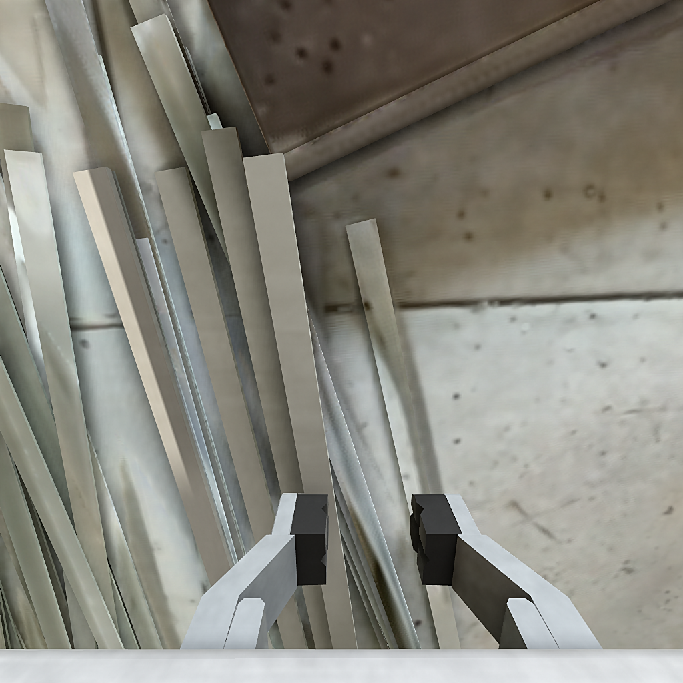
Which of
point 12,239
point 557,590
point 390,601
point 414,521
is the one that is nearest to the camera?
point 557,590

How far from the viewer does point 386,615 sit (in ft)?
0.534

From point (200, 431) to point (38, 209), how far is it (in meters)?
0.101

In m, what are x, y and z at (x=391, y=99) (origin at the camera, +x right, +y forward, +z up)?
(0.014, 0.087, 0.067)

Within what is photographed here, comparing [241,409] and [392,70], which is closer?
[392,70]

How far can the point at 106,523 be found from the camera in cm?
15.8

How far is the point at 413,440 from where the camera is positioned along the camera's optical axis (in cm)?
14.6

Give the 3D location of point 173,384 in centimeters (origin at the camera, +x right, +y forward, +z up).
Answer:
(-6.8, 12.7, -1.7)

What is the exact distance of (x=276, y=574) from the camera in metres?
0.077

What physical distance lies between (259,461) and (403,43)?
6.16 inches

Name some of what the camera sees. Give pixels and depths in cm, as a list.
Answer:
- grey strip [400,413]: 14.3 cm
- long thin strip [95,603]: 15.7 cm
- metal strip [185,467]: 13.6 cm

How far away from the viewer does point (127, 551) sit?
16.2cm

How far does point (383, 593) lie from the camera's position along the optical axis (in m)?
0.156

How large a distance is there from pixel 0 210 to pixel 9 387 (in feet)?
0.225

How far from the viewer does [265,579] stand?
7.4cm

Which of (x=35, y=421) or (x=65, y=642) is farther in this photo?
(x=65, y=642)

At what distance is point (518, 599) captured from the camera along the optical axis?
0.215ft

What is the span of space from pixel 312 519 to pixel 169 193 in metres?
0.123
